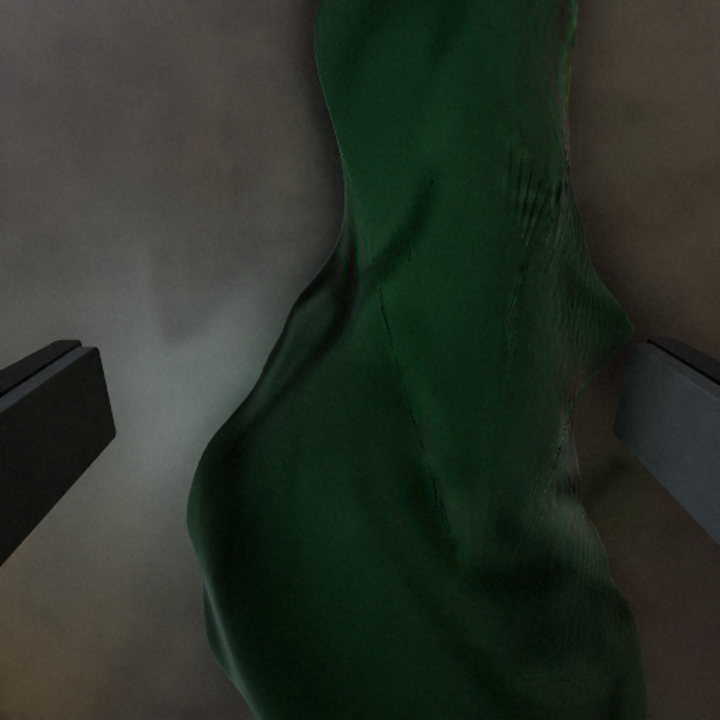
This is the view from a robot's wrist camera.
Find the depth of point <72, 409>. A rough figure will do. 8 centimeters
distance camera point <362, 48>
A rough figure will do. 7 centimeters
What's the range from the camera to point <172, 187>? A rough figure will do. 10 centimeters
